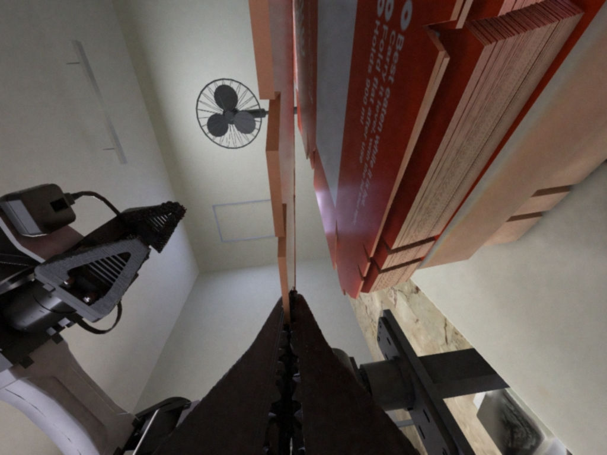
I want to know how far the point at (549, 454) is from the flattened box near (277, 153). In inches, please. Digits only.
62

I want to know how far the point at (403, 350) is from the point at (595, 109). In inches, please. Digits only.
15

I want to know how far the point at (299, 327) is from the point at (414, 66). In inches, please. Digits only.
3

